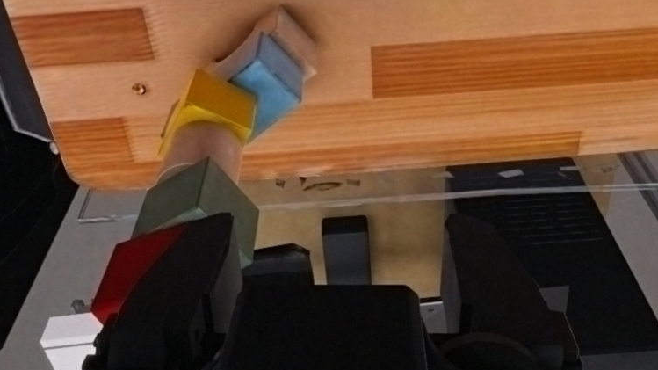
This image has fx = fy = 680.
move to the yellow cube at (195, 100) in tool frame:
5.9 cm to the left, then 0.2 cm up, then 9.6 cm forward
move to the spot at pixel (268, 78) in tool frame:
3.5 cm to the left, then 0.1 cm up, then 12.3 cm forward
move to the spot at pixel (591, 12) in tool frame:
12.1 cm to the right, then 1.2 cm up, then 18.9 cm forward
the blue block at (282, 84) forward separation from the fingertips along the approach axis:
12.4 cm
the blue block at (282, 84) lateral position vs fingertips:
2.9 cm to the left
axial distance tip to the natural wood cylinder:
7.8 cm
